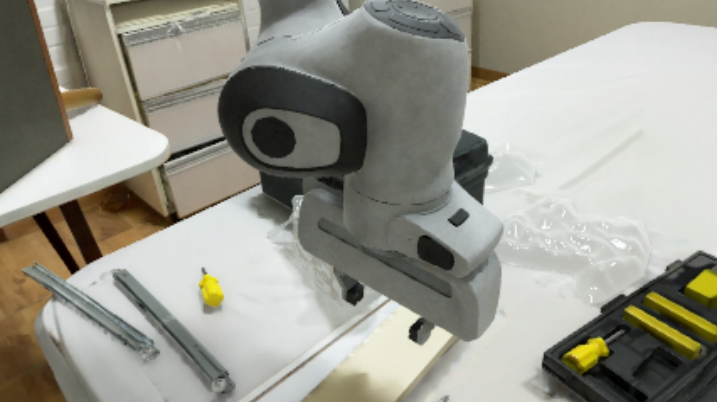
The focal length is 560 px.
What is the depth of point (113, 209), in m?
2.251
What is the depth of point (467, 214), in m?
0.438
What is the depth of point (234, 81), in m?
0.386
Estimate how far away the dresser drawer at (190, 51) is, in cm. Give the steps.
Physical span ~ 44.1 cm
Edge pixels: (126, 68), (245, 38)
Span in the image = sqrt((245 - 126)**2 + (68 - 38)**2) = 123 px
Depth = focal length * physical span / span in the image = 560 * 44.1 / 123 = 200.8 cm
